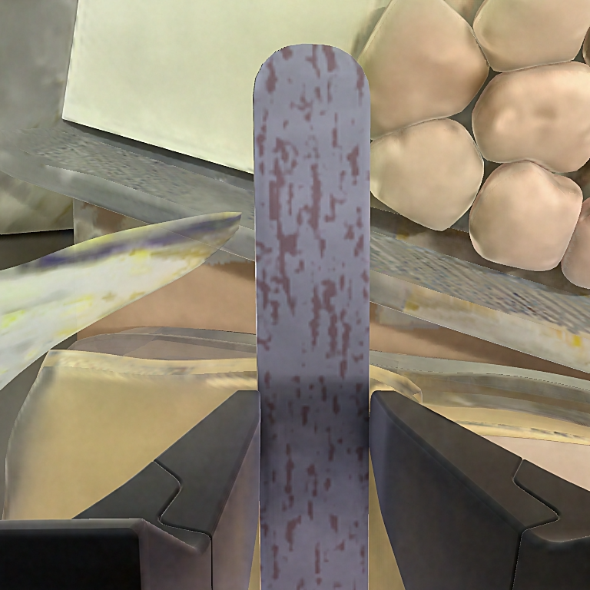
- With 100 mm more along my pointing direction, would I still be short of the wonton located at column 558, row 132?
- No.
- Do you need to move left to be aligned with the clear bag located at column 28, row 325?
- Yes.
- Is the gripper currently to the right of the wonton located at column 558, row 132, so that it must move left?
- No.
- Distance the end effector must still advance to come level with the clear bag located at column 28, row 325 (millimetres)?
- About 48 mm.
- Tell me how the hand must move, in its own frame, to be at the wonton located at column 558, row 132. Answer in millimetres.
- It's 73 mm right, 47 mm up and 68 mm forward in the gripper's frame.
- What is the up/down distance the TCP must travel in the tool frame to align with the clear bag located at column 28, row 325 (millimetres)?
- A correction of 2 mm up.
